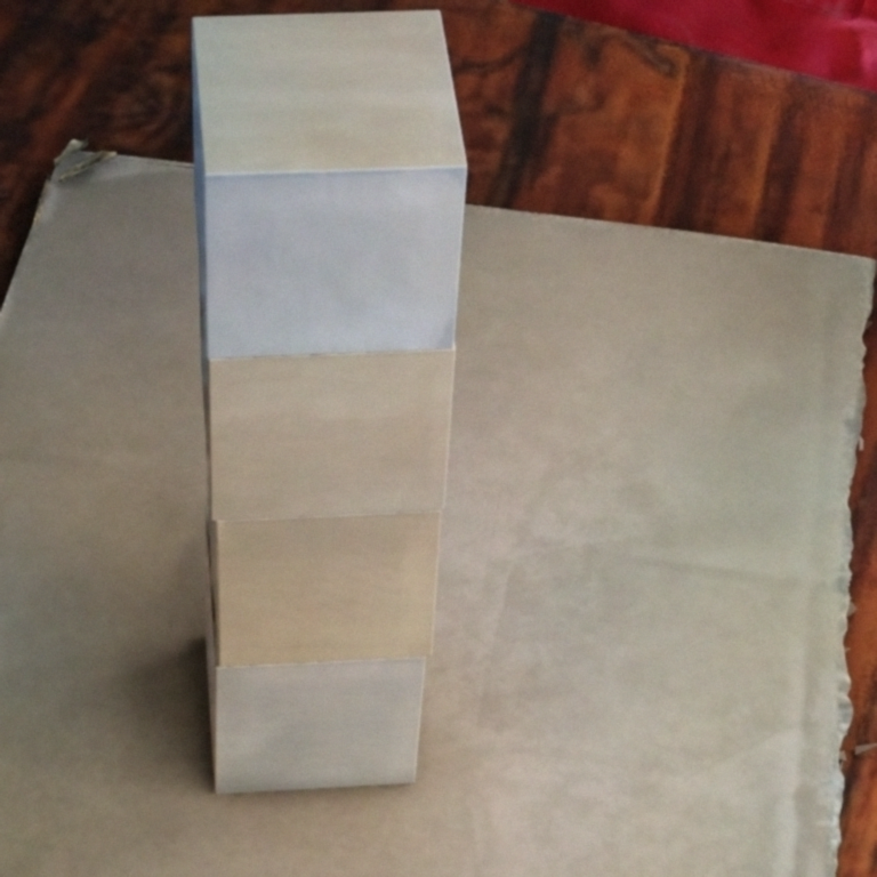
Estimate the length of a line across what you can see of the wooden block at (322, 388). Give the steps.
True size ~ 6.2 cm
Opposite edges: (203, 391), (453, 386)
Apparent size = sqrt((453 - 203)**2 + (391 - 386)**2) = 250 px
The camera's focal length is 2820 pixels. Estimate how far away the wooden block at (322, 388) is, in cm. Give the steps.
Depth = focal length * true size / apparent size = 2820 * 6.2 / 250 = 69.9 cm
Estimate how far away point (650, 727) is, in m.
0.84
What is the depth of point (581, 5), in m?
2.23
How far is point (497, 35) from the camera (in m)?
1.07
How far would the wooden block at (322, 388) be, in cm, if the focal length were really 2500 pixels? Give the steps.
Depth = focal length * true size / apparent size = 2500 * 6.2 / 250 = 62.0 cm
